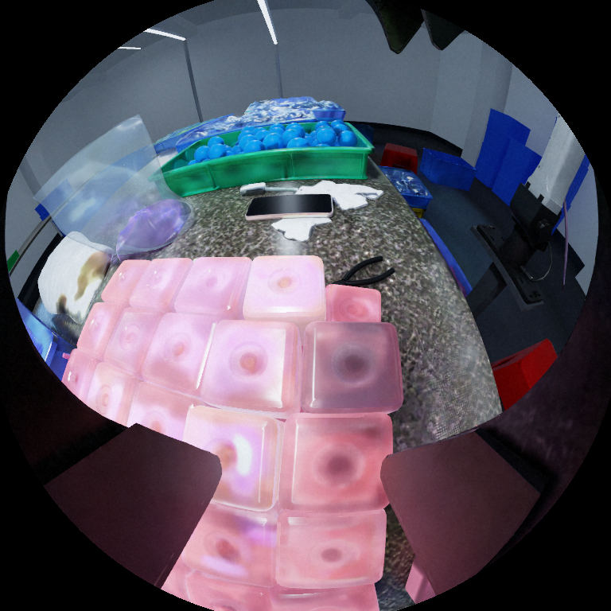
Say the depth of the spot at pixel (270, 270). In meters, please. Number only. Answer: 0.158
Say the depth of the white bag at (80, 278). In meters, please. Number only. Answer: 0.299
Say the depth of the pink cube at (368, 360). In meters, please. Number only. Answer: 0.118
